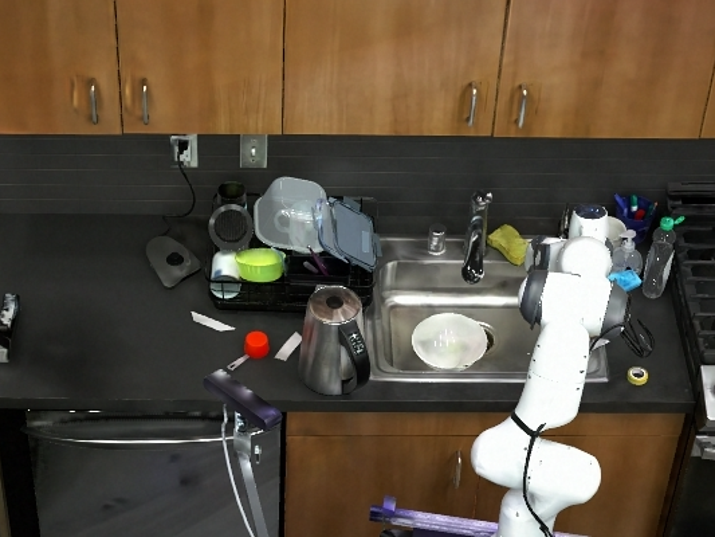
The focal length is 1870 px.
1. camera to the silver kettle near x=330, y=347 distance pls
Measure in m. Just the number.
4.09
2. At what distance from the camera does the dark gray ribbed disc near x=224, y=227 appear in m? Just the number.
4.35
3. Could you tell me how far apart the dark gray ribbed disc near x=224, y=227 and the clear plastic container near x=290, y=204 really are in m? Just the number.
0.18
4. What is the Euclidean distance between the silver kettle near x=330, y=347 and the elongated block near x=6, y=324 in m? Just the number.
0.75
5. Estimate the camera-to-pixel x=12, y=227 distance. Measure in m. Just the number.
4.55
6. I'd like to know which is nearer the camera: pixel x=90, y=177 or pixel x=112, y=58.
pixel x=112, y=58
